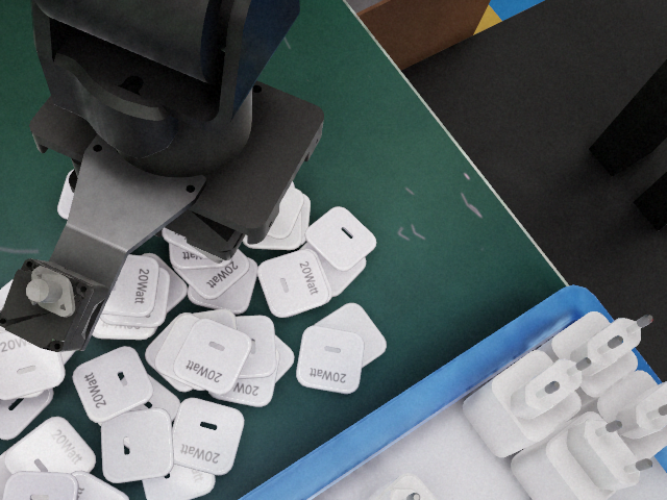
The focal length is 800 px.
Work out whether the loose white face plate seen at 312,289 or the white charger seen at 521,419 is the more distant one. the loose white face plate
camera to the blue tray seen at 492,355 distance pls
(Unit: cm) about 38.1 centimetres
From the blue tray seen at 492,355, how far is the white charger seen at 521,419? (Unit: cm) about 4.2 centimetres
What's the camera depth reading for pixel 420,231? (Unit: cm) about 43.7 centimetres
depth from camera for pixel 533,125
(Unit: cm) about 109.9 centimetres
